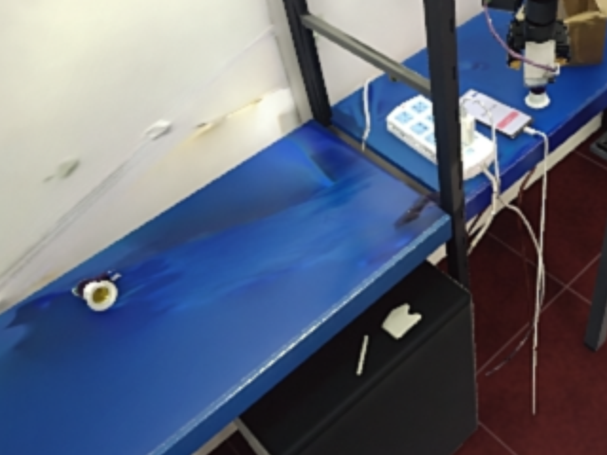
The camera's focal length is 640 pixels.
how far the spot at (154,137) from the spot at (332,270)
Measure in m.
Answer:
0.385
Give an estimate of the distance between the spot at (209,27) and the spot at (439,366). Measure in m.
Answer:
0.754
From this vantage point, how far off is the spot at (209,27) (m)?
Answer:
1.124
